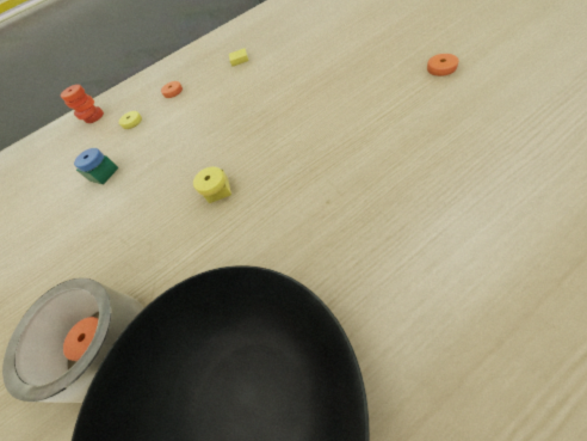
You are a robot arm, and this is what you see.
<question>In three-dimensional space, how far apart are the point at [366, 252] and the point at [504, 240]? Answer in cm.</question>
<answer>11.2</answer>
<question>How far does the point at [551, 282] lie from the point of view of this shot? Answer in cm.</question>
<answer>21.0</answer>
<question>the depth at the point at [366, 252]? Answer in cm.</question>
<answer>25.7</answer>
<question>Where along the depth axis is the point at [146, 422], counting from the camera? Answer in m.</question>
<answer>0.199</answer>
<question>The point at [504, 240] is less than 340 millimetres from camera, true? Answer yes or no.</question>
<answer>yes</answer>
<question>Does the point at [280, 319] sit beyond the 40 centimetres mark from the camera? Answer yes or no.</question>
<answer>no</answer>
